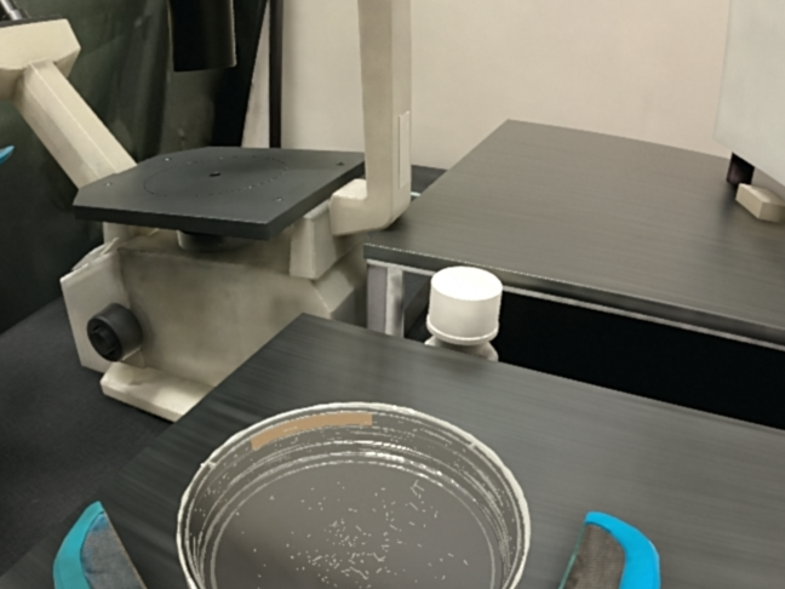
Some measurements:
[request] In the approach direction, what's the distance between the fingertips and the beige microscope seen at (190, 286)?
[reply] Roughly 26.0 cm ahead of the tips.
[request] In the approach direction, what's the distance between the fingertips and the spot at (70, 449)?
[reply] Roughly 22.5 cm ahead of the tips.
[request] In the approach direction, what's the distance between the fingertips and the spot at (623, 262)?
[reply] Roughly 18.5 cm ahead of the tips.
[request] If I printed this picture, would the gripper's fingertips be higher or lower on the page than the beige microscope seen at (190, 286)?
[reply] The gripper's fingertips are lower in the picture.
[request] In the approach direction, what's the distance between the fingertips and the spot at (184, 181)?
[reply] Roughly 27.0 cm ahead of the tips.
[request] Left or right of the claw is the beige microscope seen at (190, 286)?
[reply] Left.
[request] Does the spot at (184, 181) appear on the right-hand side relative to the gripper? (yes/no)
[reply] no
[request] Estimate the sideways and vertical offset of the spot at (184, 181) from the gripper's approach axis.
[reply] Move 13.0 cm left and 9.5 cm up.
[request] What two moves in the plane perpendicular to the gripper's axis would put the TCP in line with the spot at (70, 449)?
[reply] Move the gripper 23.2 cm left and 10.5 cm down.
